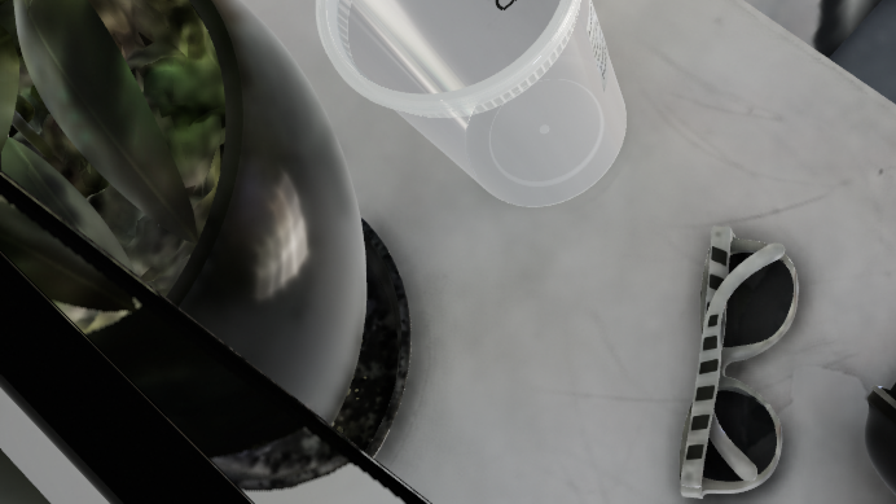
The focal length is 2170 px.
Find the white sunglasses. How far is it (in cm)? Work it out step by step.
Location: (730, 451)
Edge pixels: (725, 493), (757, 241)
Span in pixels = sqrt((757 - 725)^2 + (493 - 241)^2) = 254 px
Actual span: about 11.4 cm
Distance from the camera = focal length * actual span / span in pixels = 2170 * 11.4 / 254 = 97.4 cm
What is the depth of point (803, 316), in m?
0.949
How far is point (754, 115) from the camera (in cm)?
100.2
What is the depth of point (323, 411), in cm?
88.5
